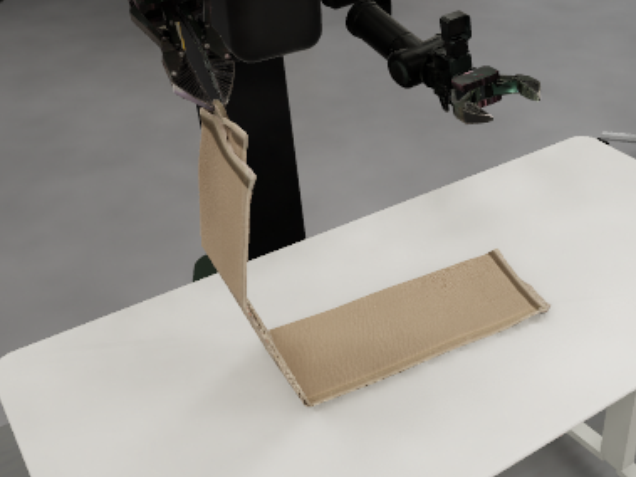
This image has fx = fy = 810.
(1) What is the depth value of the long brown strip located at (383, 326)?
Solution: about 1.21 metres
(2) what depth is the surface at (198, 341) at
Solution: about 1.24 metres
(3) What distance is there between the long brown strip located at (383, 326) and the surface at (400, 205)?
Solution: about 0.36 metres
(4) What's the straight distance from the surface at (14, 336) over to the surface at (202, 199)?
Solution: about 1.70 metres
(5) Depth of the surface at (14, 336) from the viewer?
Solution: about 2.54 metres
